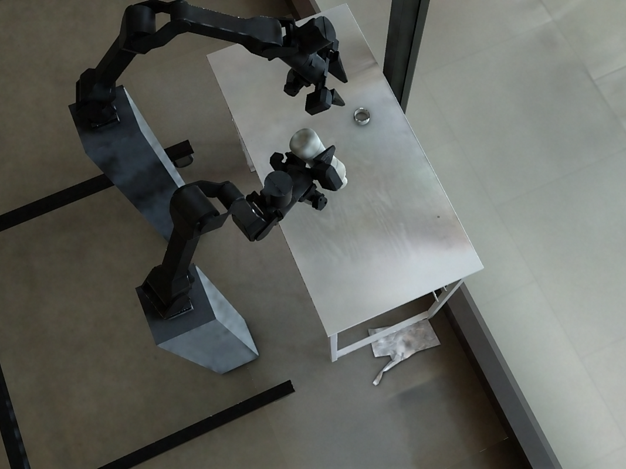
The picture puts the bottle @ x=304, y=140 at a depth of 1.33 meters.
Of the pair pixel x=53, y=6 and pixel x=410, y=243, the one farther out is pixel x=53, y=6.
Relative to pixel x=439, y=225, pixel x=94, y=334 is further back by 0.70 meters.
